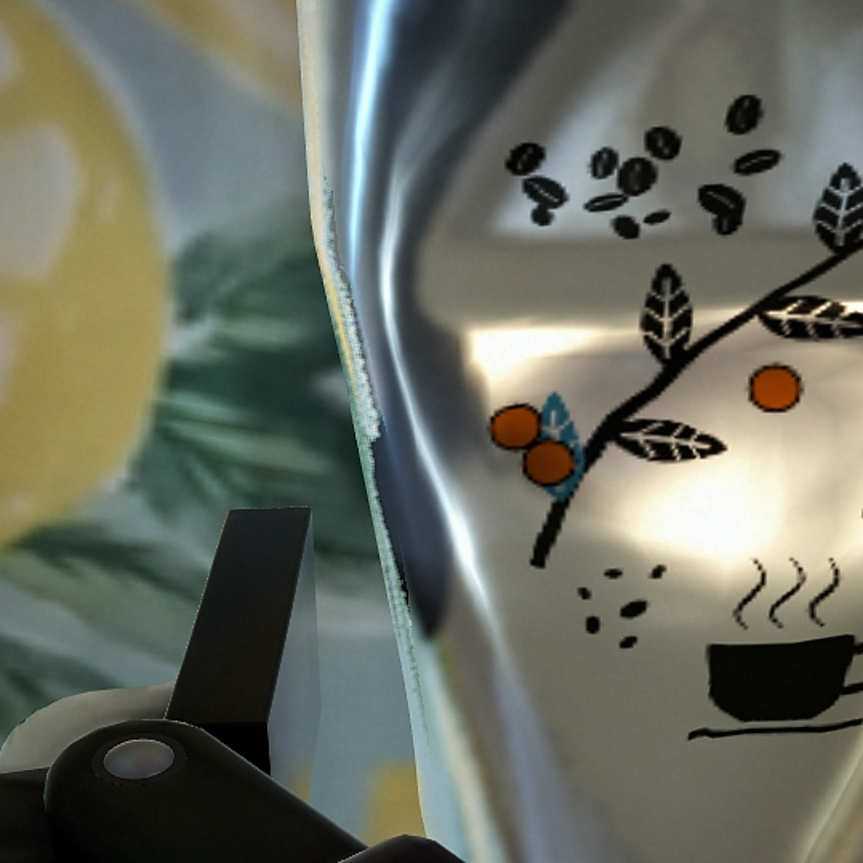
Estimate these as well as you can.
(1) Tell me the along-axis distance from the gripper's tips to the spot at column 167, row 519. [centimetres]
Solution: 3.5 cm or so.
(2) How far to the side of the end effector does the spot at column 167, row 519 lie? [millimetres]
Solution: Looks like 65 mm left.
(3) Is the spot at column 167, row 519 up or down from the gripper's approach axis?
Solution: It's down.
